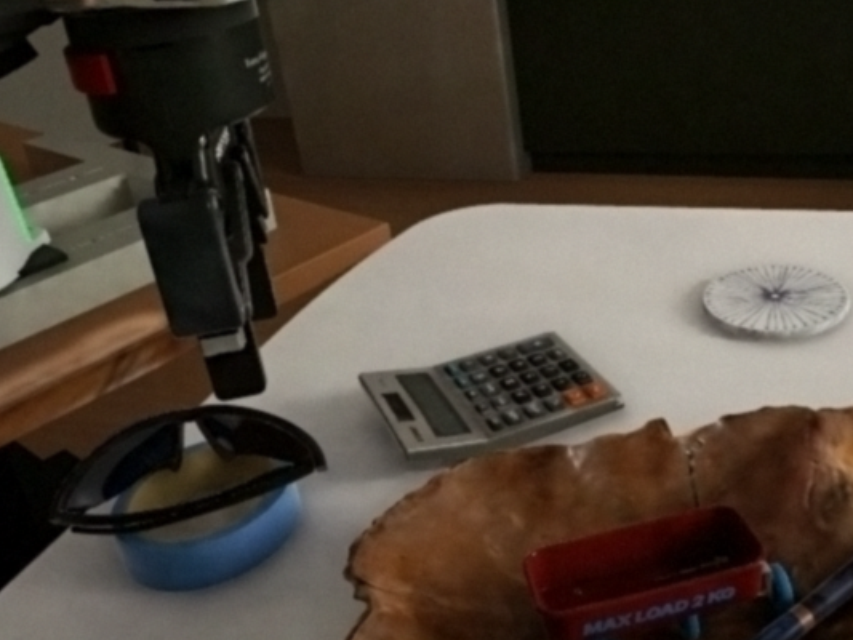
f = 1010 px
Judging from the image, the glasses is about 12.7 cm long.
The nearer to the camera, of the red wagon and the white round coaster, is the red wagon.
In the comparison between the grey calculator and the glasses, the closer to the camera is the glasses.
